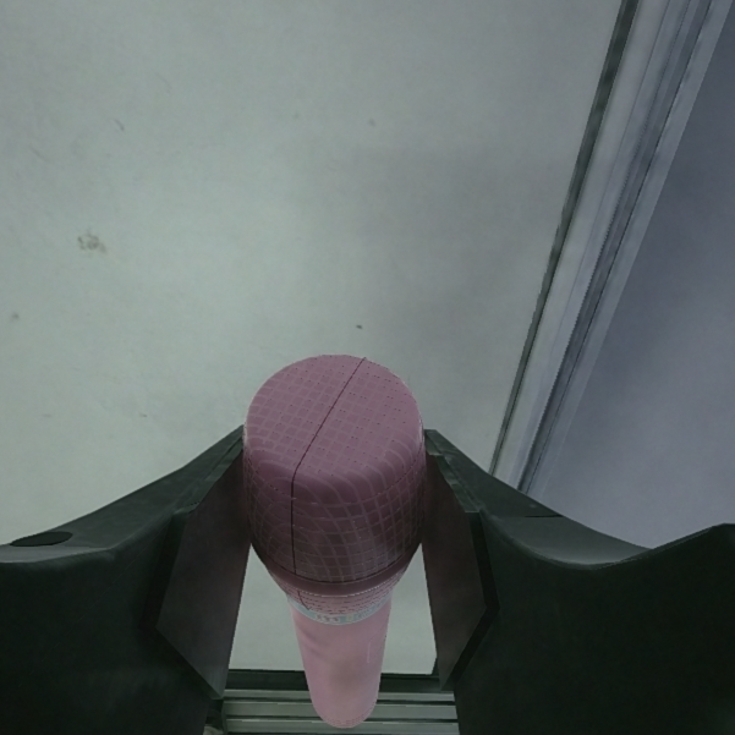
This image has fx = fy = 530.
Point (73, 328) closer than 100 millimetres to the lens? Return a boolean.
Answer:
false
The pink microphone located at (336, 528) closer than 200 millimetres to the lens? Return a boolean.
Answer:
true
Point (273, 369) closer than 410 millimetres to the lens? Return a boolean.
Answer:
true
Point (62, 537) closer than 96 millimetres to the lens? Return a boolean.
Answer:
true
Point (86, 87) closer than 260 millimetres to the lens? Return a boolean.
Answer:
true
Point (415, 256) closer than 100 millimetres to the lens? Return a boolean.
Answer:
false
